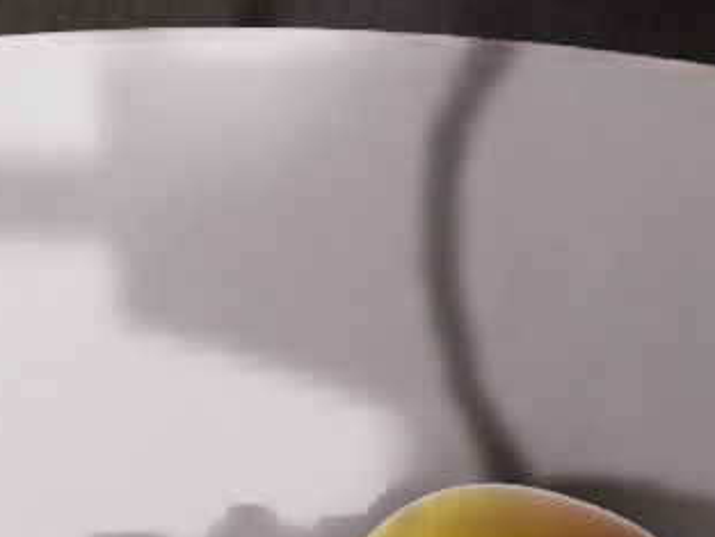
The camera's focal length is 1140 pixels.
How far is the surface at (318,220) away from the surface at (170,188) (centimeters)? ~2.4 centimetres
How much distance separates the camera from the surface at (318,220) (centimeters)? ~18.3 centimetres
Checking: how far is the surface at (592,167) from the surface at (83,126) (centimeters)? ~8.1 centimetres
